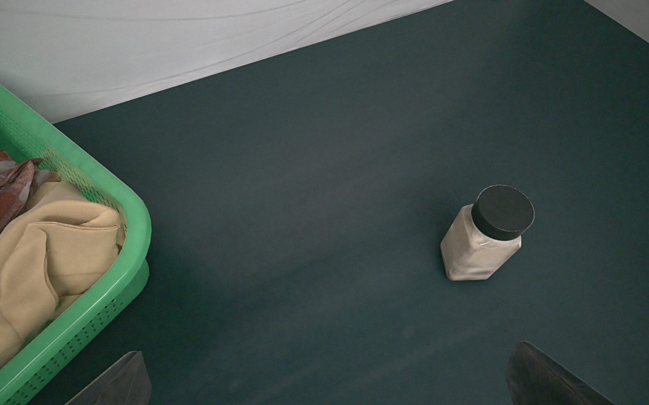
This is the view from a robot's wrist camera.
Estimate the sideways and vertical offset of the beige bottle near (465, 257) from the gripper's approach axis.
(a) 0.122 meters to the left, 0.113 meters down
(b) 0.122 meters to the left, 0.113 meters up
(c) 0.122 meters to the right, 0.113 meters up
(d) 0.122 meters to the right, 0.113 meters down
d

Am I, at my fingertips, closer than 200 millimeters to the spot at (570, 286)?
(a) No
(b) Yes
a

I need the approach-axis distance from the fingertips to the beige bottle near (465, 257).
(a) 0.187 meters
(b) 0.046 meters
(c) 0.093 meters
a

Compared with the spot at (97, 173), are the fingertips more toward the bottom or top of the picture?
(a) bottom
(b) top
a

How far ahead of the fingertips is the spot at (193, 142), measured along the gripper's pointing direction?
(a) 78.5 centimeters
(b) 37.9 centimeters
b

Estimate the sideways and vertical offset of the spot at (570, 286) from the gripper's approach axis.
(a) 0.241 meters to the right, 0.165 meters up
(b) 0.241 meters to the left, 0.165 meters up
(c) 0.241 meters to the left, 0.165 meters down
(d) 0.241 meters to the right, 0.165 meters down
d

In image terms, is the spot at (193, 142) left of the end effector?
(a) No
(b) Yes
b

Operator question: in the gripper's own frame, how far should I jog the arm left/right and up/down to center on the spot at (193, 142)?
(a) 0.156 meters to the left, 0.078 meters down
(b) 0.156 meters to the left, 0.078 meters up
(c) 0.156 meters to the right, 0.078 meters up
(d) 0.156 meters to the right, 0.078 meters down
a

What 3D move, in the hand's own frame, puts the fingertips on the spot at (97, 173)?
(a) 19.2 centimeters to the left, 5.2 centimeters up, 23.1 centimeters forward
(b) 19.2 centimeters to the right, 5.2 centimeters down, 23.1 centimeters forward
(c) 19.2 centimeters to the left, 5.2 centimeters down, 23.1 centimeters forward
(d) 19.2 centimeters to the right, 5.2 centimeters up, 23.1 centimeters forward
c

